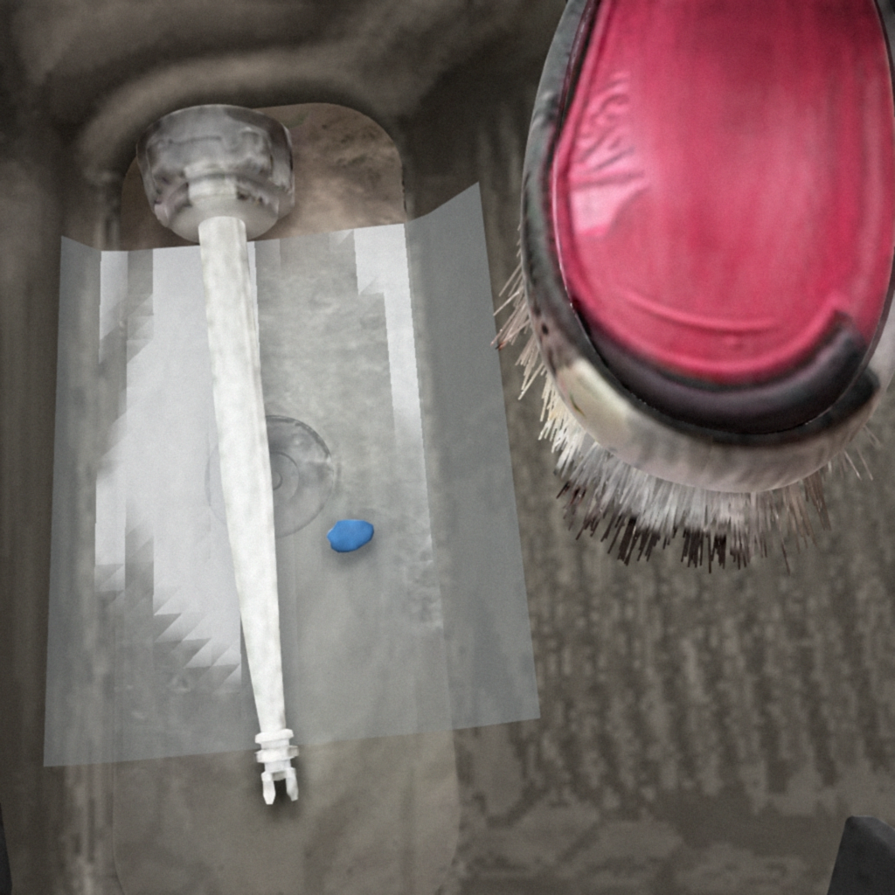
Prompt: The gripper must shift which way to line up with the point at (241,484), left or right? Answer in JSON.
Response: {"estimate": "left"}

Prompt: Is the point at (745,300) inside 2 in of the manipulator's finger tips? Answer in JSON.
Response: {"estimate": false}

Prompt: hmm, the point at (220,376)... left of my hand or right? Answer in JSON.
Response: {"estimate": "left"}

